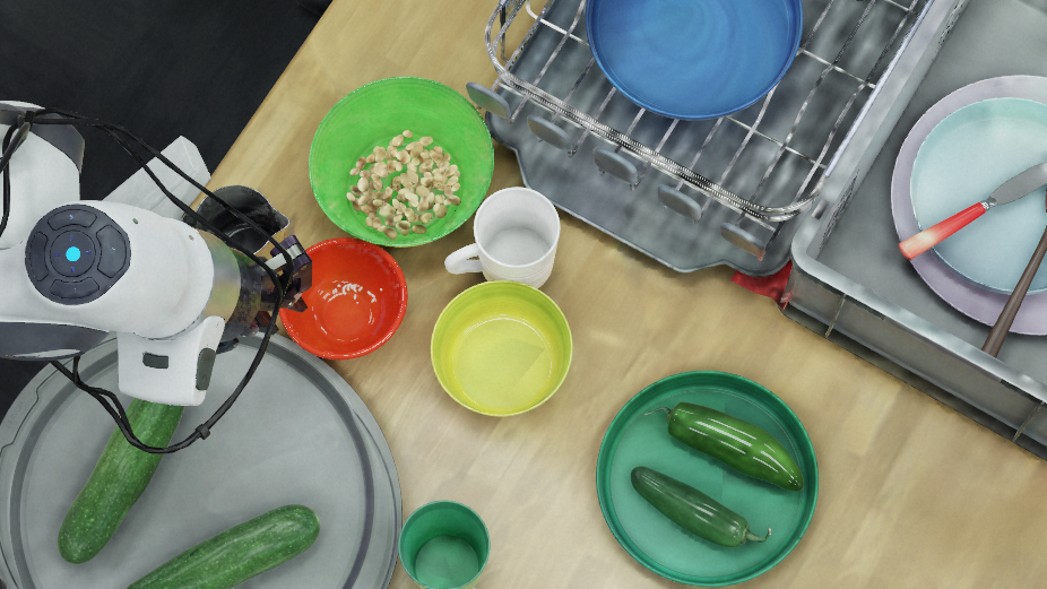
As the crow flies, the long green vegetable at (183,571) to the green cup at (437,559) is 0.21 meters.
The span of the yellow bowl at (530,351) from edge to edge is 0.12 meters.
